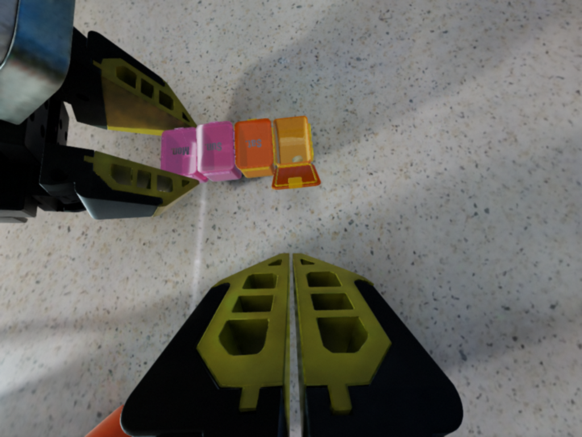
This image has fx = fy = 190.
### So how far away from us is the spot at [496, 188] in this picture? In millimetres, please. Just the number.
153

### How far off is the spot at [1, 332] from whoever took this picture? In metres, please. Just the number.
0.158

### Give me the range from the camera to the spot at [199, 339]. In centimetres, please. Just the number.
4.4

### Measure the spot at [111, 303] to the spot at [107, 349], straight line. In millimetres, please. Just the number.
34

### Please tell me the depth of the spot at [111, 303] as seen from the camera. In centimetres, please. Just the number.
15.6

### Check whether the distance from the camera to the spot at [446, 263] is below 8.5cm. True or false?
false

